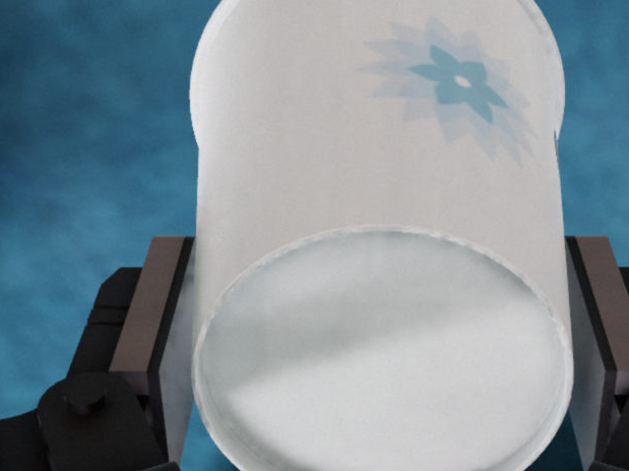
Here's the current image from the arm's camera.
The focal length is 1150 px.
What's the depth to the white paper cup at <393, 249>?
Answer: Approx. 15.3 cm
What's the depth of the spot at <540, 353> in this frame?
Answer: Approx. 16.2 cm
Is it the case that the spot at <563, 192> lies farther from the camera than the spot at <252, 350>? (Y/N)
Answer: Y
